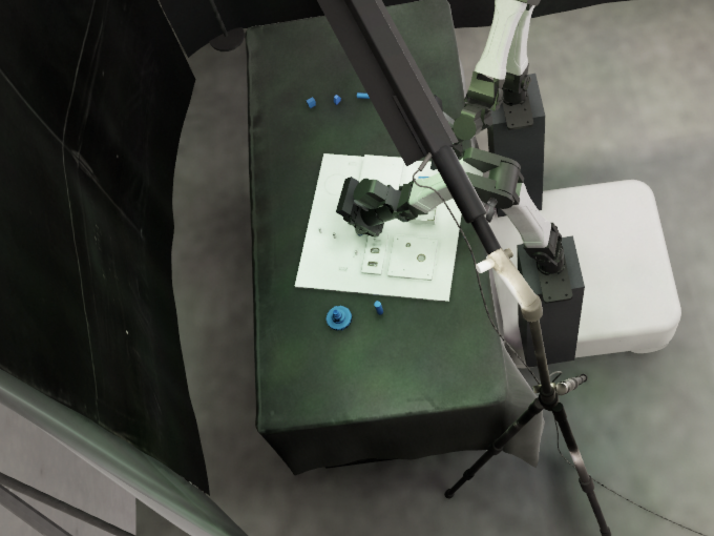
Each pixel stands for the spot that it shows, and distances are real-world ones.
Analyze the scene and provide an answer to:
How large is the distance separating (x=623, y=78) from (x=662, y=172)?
0.41 metres

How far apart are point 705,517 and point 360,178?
139.2cm

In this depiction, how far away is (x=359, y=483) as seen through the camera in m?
2.88

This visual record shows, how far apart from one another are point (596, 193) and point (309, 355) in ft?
3.81

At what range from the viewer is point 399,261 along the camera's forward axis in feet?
7.66

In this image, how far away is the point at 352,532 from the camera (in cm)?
282.6

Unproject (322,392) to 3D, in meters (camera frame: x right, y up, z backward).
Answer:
(-0.079, -0.291, -2.236)

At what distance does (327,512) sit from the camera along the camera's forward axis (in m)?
2.86

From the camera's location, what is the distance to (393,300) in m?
2.31

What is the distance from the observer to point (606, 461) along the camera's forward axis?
2790 millimetres

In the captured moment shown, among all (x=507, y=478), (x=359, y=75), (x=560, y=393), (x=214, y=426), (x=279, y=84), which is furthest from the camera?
(x=214, y=426)

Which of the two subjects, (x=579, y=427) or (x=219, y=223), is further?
(x=219, y=223)

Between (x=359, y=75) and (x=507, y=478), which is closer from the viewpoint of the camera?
(x=359, y=75)

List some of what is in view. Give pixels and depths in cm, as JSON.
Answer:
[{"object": "light stand", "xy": [378, 70], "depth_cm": 167.5}]

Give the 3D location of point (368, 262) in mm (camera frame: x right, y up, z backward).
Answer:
(27, 14, -2346)

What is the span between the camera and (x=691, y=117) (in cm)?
324.1

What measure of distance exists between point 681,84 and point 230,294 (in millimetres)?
1747

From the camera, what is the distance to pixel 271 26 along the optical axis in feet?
8.95
